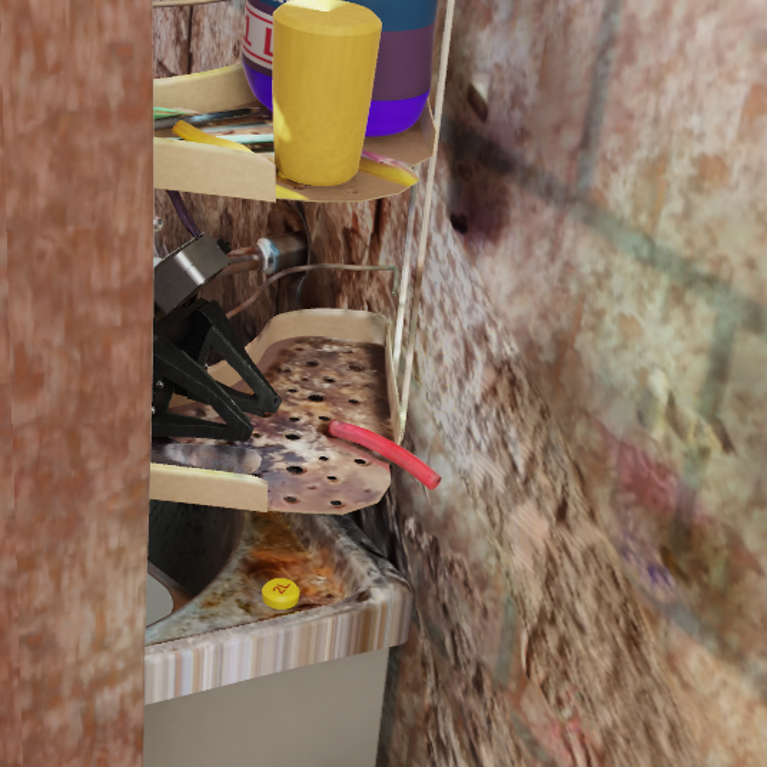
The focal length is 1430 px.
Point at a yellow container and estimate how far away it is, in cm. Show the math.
Pixel: (311, 73)
Edge pixels: (272, 91), (371, 93)
Apparent span = √((371 − 272)² + (93 − 91)²) = 99 px
Real span ≈ 5.7 cm
Distance = focal length × real span / apparent span = 1430 × 5.7 / 99 = 82.3 cm
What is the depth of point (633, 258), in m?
0.860
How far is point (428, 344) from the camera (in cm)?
109.3
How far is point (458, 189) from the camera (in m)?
1.020
